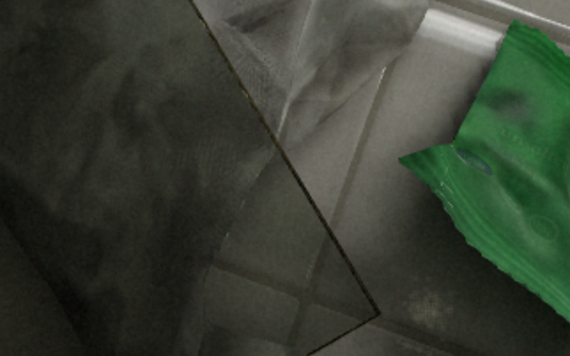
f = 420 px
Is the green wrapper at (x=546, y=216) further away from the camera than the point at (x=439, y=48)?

Nope.

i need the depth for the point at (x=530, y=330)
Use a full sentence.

Measured from the camera, the point at (x=530, y=330) is 0.135 m away.

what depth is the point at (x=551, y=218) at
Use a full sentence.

In this image, the depth of the point at (x=551, y=218) is roughly 0.114 m.

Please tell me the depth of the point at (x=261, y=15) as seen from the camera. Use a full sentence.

Relative to the camera, the point at (x=261, y=15) sits at a depth of 0.117 m.

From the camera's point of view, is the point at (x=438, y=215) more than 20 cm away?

Nope.

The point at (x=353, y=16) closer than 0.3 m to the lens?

Yep.

